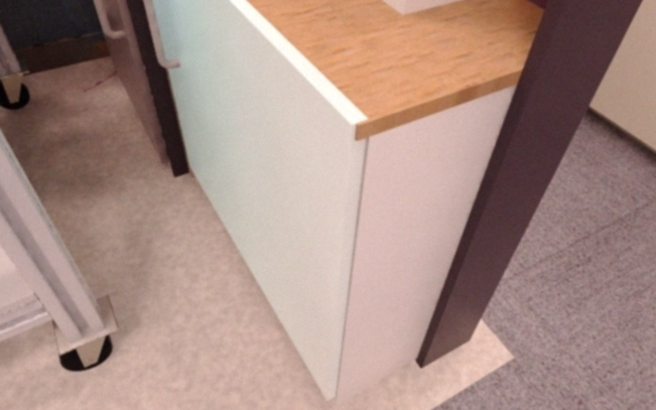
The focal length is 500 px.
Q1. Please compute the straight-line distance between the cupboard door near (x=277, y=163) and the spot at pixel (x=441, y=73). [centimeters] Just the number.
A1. 16.6

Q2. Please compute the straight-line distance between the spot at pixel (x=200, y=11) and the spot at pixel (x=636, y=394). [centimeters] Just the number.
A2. 69.2

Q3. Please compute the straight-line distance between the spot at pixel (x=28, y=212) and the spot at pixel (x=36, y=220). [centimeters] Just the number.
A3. 1.2

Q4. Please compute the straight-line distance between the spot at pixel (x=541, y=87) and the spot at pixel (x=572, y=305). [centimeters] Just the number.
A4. 49.6

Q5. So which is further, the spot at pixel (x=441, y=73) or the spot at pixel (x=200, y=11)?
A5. spot at pixel (x=200, y=11)

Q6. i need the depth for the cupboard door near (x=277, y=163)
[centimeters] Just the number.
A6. 43.1

